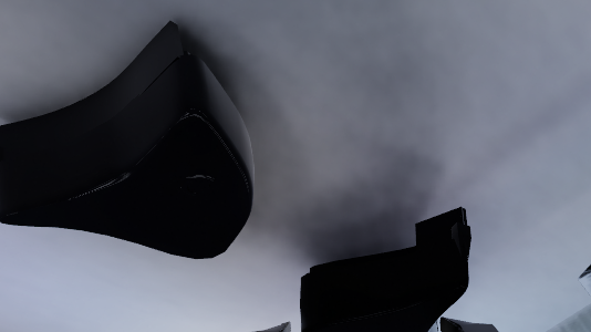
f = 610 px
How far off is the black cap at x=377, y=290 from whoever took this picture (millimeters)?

211mm

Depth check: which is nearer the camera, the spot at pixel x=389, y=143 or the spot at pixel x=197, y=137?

the spot at pixel x=197, y=137

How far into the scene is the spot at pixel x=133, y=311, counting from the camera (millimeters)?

265mm

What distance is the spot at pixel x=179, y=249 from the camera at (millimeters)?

194mm

